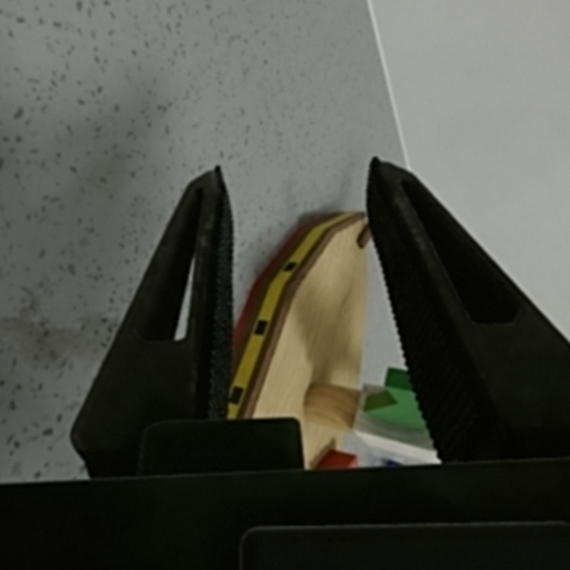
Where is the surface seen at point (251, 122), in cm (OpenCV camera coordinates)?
(-2.1, -9.1, 25.2)

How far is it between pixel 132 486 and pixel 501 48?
41.9 cm

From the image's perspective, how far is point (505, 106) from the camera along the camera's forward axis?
40.2 cm

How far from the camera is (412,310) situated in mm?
92

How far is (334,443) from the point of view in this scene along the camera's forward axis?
1.004 ft

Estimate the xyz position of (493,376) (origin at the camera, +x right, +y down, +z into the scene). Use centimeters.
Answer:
(2.8, 1.1, 7.3)

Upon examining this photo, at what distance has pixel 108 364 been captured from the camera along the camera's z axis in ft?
0.243

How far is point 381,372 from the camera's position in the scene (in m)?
0.445

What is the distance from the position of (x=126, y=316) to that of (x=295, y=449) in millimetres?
39

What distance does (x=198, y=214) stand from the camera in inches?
4.45

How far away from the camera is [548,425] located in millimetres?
68

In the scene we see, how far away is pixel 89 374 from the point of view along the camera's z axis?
0.178 metres

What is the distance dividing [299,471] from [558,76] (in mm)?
417

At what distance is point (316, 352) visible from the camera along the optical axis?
0.917 feet

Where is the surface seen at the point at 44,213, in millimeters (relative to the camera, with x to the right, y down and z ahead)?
(-84, -26, 155)
